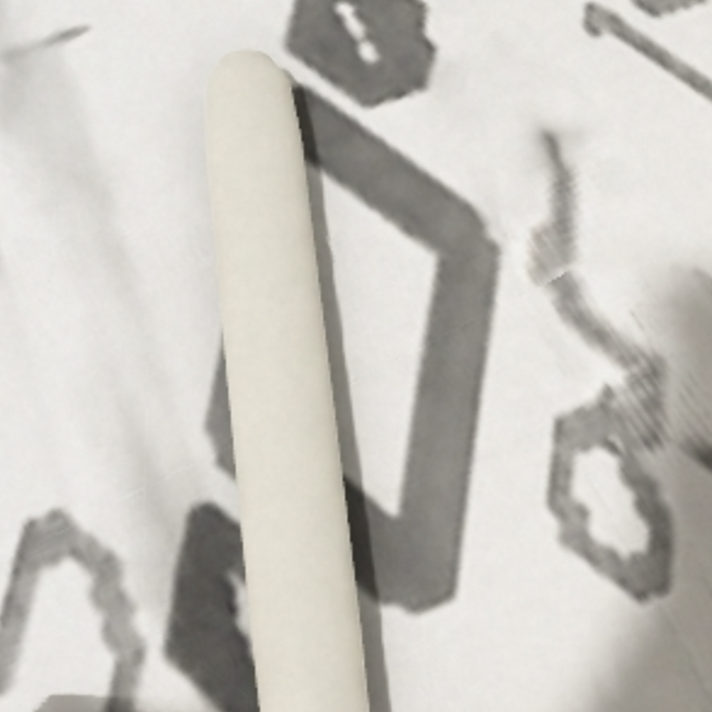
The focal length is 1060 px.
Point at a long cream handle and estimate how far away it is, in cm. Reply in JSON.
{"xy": [270, 161], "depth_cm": 13.1}
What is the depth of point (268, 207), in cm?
12.8
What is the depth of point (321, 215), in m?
0.14
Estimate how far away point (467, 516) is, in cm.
12.8
